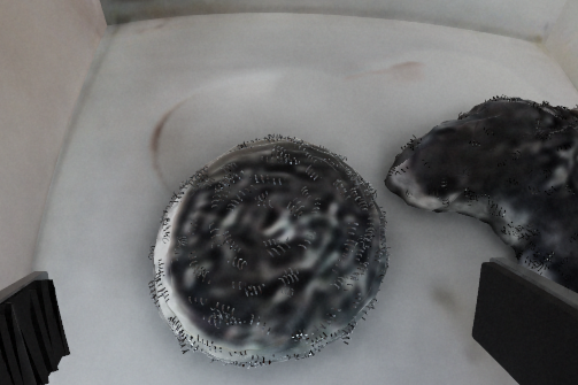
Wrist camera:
point (315, 338) side-to-side offset from the jaws:
right: 1.4 centimetres
pre-approach end effector alignment for point (550, 229):
right: 11.5 centimetres and up: 0.8 centimetres
the round steel scrubber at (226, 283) axial distance ahead of gripper:
3.4 centimetres
end effector to point (550, 229) axial:
5.4 centimetres
the round steel scrubber left/right of gripper:
left
